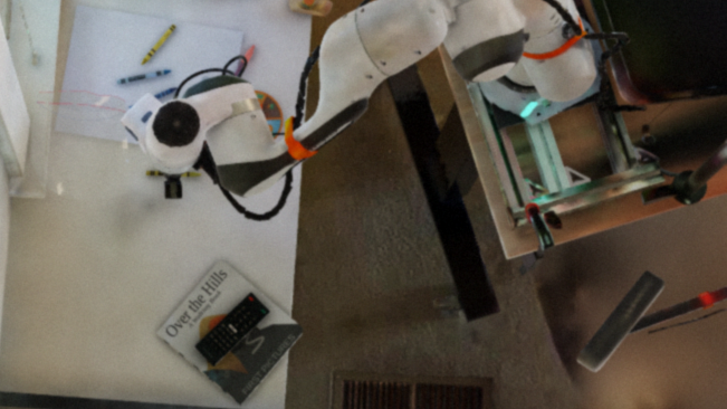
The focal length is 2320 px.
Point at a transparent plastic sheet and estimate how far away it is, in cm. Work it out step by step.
Location: (77, 132)
Edge pixels: (80, 90), (80, 199)
Apparent span = 199 - 90 = 109 px
Actual span ~ 17.7 cm
Depth = focal length * actual span / apparent span = 2320 * 17.7 / 109 = 376.7 cm
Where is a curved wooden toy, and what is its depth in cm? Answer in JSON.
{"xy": [317, 10], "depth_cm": 384.3}
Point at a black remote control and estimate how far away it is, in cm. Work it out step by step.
Location: (213, 340)
Edge pixels: (203, 357), (260, 301)
Apparent span = sqrt((260 - 203)**2 + (357 - 301)**2) = 80 px
Actual span ~ 12.9 cm
Depth = focal length * actual span / apparent span = 2320 * 12.9 / 80 = 374.1 cm
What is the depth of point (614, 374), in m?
4.89
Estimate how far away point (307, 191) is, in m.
4.92
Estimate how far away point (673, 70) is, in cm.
389.4
